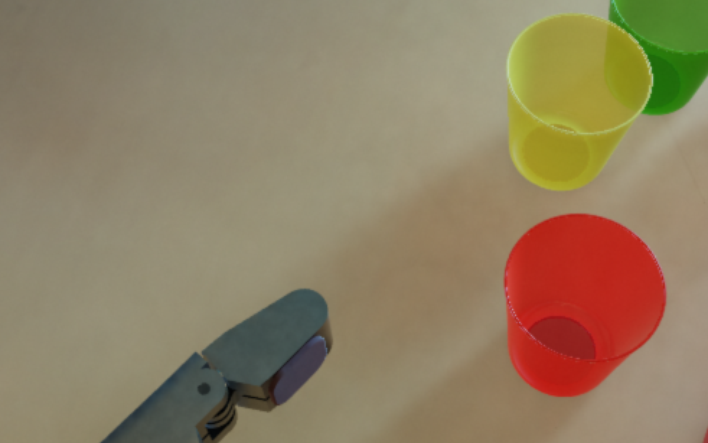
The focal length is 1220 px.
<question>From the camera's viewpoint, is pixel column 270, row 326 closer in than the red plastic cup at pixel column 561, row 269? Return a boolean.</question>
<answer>true</answer>
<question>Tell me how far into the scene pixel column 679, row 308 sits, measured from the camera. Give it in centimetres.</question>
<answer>66.7</answer>
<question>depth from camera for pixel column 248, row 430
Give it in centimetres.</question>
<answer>63.5</answer>
